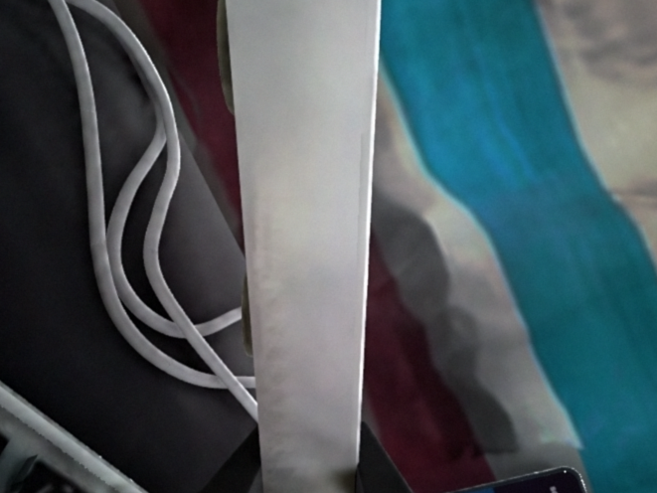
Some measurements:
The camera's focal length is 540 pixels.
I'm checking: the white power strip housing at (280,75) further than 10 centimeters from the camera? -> No
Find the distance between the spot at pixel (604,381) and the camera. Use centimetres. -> About 33.1 centimeters
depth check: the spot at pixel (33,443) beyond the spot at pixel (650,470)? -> No
